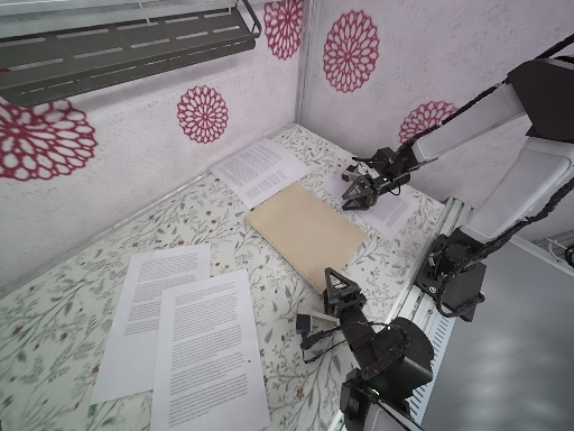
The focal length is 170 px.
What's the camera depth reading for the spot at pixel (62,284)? 429 millimeters.
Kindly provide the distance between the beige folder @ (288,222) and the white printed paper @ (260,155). 342 millimeters.
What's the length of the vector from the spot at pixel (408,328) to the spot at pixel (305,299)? 226 millimeters.
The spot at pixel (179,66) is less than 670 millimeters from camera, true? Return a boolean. True
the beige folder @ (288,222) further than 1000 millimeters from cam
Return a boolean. False
